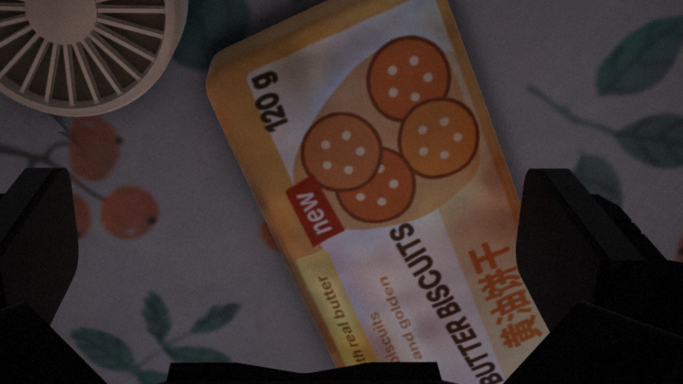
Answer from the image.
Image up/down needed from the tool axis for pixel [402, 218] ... Down.
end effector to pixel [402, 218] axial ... 7.8 cm.
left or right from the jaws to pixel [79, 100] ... Left.
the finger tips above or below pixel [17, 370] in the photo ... Above.
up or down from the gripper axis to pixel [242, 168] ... Down.
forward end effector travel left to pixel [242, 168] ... 8.4 cm.
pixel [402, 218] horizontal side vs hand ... Right.
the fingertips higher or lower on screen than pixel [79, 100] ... Lower.
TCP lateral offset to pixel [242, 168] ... Left 1.6 cm.
